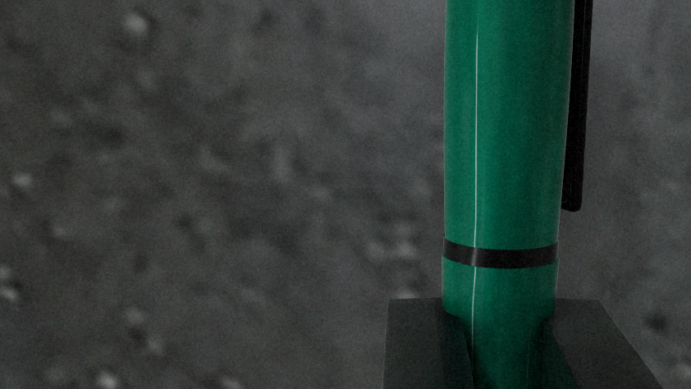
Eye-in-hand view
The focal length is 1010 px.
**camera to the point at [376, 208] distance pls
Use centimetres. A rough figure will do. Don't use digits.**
Sixteen centimetres.

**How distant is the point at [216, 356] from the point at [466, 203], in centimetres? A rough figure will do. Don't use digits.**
Eight centimetres.

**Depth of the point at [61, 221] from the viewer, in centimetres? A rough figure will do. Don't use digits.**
Sixteen centimetres.

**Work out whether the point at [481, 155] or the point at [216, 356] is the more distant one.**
The point at [216, 356].

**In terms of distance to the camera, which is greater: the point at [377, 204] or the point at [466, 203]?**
The point at [377, 204].

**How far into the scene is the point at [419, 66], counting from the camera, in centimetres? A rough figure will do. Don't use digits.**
Fifteen centimetres.

